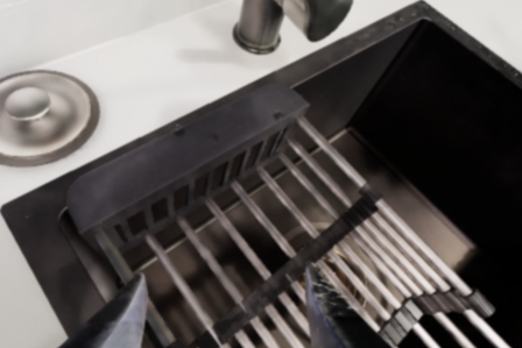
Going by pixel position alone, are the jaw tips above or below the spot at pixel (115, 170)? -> Below
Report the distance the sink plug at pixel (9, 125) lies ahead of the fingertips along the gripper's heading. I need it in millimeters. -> 144mm
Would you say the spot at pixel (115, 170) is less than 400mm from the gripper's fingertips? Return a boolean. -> True
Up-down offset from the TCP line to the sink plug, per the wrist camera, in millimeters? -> Up: 9mm
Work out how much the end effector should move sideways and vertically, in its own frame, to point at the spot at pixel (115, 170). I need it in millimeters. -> Left: 83mm; down: 19mm
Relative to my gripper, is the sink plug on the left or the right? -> Left
